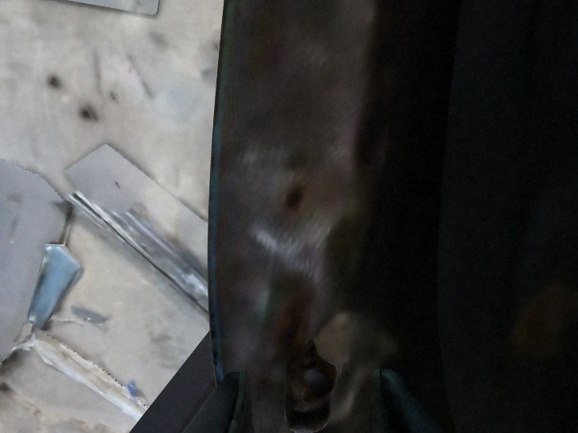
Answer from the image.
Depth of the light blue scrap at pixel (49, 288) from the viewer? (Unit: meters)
1.263
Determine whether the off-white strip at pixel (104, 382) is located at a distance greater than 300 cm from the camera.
No.
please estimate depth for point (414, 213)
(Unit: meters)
0.105
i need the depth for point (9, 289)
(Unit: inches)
51.1
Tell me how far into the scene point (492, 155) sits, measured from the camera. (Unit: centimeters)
12.1
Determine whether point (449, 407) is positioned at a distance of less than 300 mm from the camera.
Yes.
